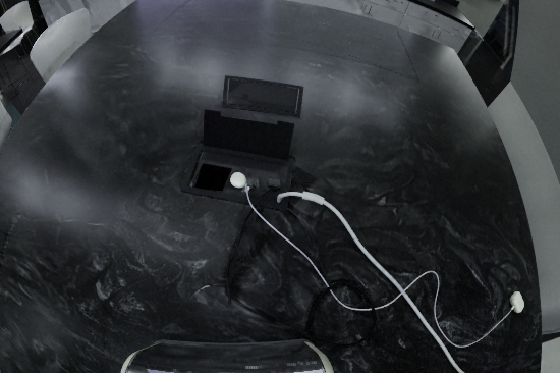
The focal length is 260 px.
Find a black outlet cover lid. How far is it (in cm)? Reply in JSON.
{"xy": [227, 130], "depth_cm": 53.0}
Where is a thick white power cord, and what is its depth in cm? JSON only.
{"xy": [320, 200], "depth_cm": 49.0}
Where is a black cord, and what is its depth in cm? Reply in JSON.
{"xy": [314, 311], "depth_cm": 41.1}
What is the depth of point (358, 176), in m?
0.575
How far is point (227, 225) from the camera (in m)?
0.474
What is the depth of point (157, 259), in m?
0.418
